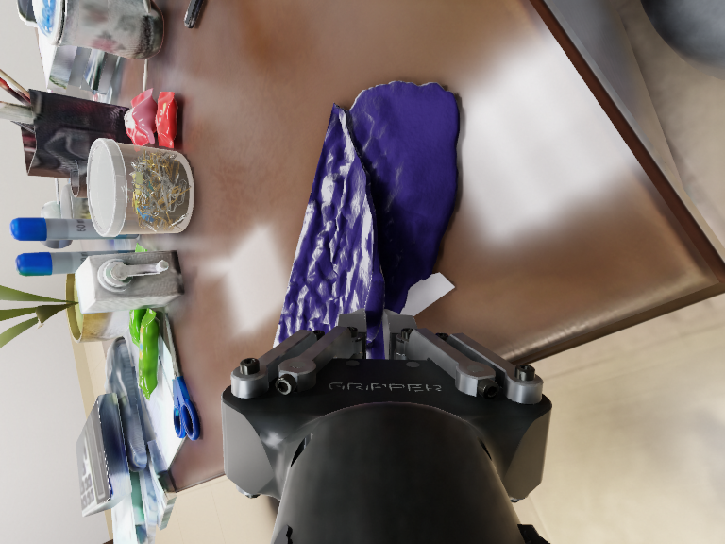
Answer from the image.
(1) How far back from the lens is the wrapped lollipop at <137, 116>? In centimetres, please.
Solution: roughly 48.0 cm
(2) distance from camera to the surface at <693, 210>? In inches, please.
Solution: roughly 6.9 in
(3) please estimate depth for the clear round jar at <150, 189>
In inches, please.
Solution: roughly 16.4 in
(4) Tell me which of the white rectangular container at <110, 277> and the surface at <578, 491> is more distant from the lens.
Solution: the surface at <578, 491>
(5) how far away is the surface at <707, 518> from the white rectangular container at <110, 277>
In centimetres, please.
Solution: roughly 104.7 cm
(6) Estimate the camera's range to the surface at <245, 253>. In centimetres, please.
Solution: roughly 38.9 cm
